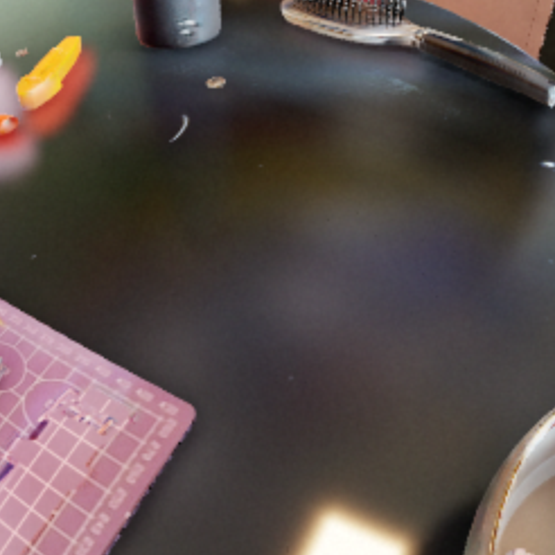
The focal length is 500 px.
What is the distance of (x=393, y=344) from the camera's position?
0.606 ft

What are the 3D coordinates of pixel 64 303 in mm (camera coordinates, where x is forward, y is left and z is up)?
(197, 89, -9)

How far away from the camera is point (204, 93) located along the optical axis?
12.26 inches

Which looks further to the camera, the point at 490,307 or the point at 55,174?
the point at 55,174

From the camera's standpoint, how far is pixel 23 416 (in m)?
0.159

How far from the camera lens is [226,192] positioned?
0.794 ft

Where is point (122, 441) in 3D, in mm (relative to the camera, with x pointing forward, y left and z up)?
(154, 51, -53)

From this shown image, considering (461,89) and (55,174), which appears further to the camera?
(461,89)

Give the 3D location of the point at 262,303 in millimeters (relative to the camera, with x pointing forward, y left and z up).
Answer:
(197, 6, -10)

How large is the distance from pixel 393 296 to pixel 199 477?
10.4 cm

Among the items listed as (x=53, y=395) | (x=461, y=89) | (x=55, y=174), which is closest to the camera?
(x=53, y=395)

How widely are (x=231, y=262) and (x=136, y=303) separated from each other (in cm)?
4.3

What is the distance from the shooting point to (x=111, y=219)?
0.755ft

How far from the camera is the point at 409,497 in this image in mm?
146

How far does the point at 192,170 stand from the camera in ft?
0.836

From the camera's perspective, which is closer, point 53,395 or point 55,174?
point 53,395

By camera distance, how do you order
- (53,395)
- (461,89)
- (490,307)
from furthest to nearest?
(461,89), (490,307), (53,395)

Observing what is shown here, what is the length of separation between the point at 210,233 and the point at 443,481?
14.1cm

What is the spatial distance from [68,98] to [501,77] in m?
0.306

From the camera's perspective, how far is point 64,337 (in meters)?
0.182

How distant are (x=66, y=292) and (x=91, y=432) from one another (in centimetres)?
6.9

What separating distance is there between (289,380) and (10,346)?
0.111 meters

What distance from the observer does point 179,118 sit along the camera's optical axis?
0.290m
